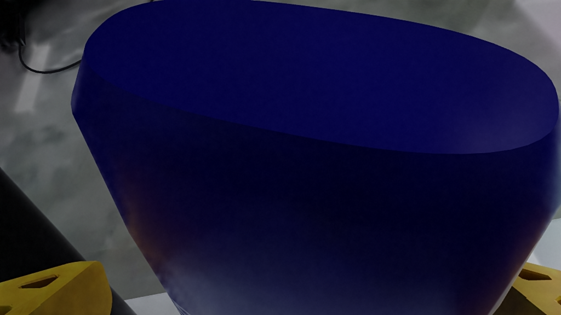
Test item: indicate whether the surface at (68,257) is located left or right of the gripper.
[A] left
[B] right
A
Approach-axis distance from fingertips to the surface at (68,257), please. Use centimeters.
1.8 cm
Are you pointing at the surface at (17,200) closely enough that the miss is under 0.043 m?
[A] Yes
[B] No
B
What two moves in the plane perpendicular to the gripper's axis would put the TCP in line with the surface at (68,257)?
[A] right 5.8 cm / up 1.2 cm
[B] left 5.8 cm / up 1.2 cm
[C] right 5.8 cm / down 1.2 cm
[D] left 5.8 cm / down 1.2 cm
D
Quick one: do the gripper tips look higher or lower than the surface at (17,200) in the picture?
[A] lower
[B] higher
A
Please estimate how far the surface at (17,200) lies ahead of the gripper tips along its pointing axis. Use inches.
0.4 in
